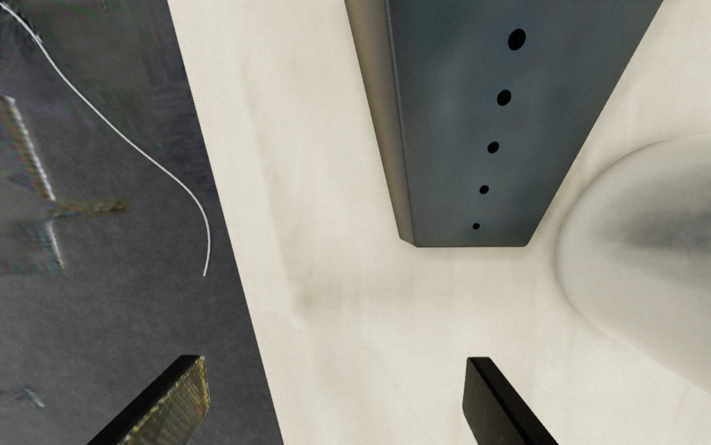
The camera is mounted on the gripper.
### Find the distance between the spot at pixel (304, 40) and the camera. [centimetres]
9.1

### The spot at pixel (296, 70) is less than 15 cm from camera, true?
Yes.

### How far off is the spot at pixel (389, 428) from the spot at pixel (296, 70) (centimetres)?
19.9

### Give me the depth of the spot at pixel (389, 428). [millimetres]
132

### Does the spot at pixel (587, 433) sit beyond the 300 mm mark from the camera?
No.

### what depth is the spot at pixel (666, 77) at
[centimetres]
9.4

